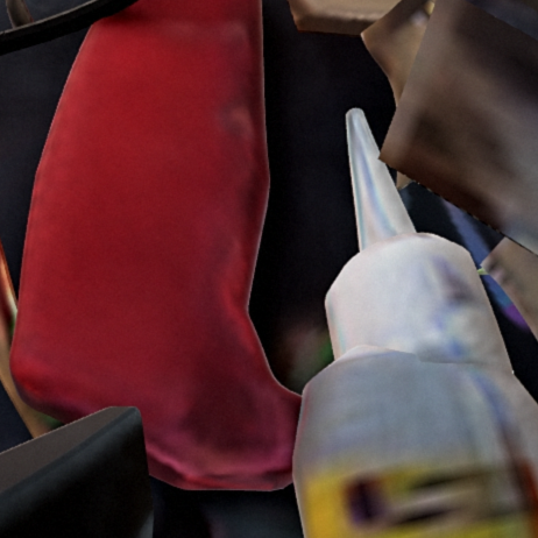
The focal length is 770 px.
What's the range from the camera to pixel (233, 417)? 97 mm
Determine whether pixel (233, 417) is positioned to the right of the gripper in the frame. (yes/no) no
